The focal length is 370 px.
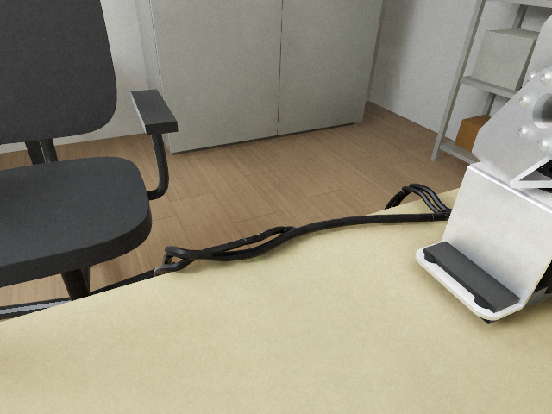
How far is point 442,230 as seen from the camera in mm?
261

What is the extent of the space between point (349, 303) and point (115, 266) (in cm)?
141.0

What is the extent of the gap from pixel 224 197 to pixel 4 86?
3.433ft

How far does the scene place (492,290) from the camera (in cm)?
19.8

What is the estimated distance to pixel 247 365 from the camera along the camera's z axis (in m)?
0.17

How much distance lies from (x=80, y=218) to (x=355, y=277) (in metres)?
0.83

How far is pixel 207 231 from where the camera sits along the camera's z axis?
5.369ft

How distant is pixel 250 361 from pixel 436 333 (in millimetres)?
95

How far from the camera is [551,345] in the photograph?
0.18m

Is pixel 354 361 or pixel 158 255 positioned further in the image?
pixel 158 255

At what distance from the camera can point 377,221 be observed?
0.857 feet

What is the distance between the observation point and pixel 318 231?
10.06 inches

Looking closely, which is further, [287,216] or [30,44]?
[287,216]

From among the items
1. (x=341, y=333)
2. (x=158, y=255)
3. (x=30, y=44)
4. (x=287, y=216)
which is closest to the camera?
(x=341, y=333)

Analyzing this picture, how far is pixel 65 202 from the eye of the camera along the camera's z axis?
3.066 ft

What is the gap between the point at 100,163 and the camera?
111.3 centimetres

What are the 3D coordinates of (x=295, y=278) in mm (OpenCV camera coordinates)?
(11, 41, 217)

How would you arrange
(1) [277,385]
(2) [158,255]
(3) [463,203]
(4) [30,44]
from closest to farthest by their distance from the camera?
1. (1) [277,385]
2. (3) [463,203]
3. (4) [30,44]
4. (2) [158,255]

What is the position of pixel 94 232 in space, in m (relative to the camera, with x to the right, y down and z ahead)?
(-0.408, 0.057, 0.838)

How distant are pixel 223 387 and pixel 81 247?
2.441 feet

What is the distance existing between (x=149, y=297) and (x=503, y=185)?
0.636 ft

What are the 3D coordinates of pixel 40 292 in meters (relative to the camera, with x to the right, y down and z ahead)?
(-0.831, 0.302, 1.311)

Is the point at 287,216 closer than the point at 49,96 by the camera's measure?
No
